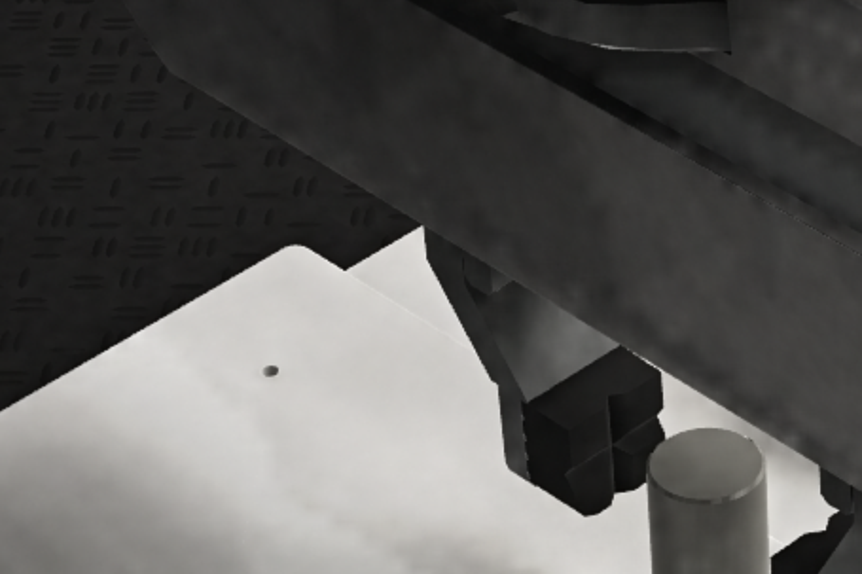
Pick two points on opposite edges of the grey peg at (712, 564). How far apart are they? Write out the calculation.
True size ≈ 1.6 cm
Opposite edges: (652, 567), (769, 563)
Size in pixels = √((769 − 652)² + (567 − 563)²) = 117 px
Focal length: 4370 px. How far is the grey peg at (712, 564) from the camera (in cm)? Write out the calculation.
Distance from the camera = focal length × true size / size in pixels = 4370 × 1.6 / 117 = 59.8 cm
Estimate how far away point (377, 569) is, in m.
0.63
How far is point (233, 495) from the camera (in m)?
0.64
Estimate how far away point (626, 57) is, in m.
0.53
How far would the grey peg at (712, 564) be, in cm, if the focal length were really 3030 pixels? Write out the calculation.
Distance from the camera = focal length × true size / size in pixels = 3030 × 1.6 / 117 = 41.4 cm
